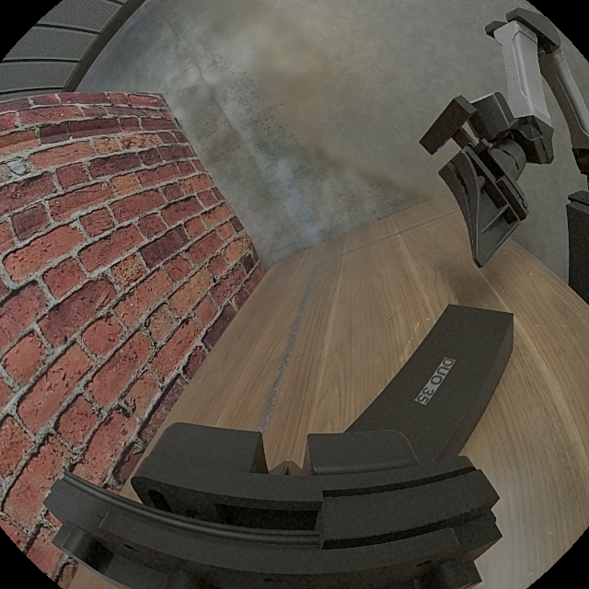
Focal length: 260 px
Along the camera's viewing axis, the spot at pixel 543,446 is 116 mm out.
The range from the camera to the spot at pixel 278,404 is 351 mm.
In the depth comparison of the spot at pixel 301,463 and the spot at pixel 362,357, the closer one is the spot at pixel 301,463.
The distance from the spot at pixel 301,463 to the spot at pixel 543,446 is 247 mm.
Checking the spot at pixel 248,317 against the spot at pixel 399,500, the farther from the camera turns out to be the spot at pixel 248,317.
Relative to the camera, the spot at pixel 340,37 sits at a depth of 570 mm.
